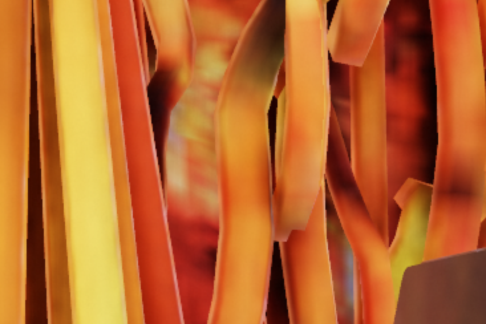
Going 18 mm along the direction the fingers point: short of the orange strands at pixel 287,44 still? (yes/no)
Yes
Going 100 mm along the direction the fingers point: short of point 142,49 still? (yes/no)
No
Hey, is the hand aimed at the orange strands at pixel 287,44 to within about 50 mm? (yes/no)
Yes
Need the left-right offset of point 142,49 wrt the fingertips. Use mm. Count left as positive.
-2
